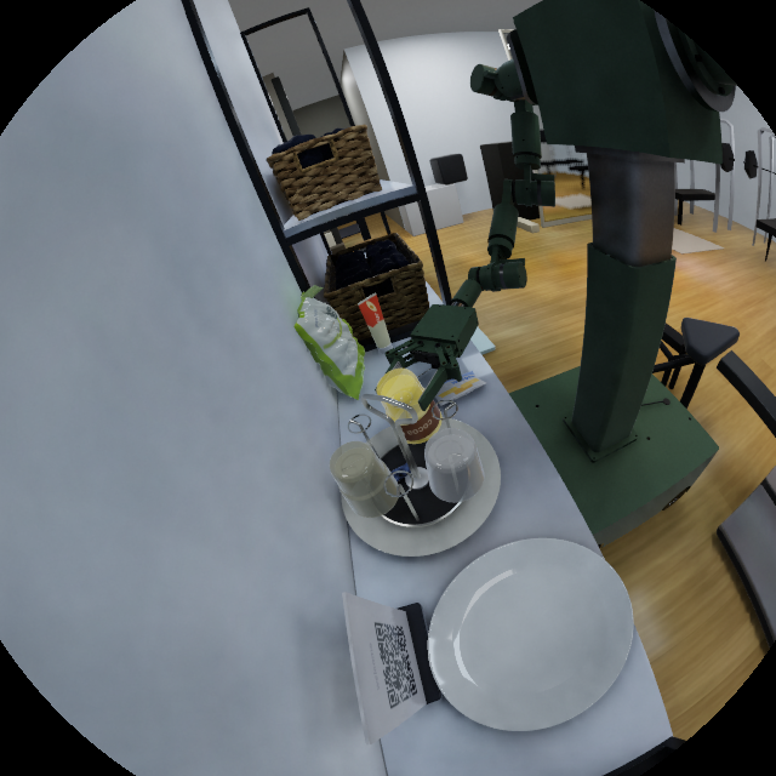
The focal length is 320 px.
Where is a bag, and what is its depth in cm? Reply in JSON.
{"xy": [319, 317], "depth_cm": 67.2}
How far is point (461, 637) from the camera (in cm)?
32.6
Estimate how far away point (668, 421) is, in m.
0.709
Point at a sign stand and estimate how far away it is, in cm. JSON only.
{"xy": [404, 686], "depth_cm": 24.1}
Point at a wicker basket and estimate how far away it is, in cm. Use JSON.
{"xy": [337, 187], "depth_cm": 68.0}
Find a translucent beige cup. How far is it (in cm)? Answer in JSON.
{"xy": [369, 491], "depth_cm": 42.7}
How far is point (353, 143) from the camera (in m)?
0.615
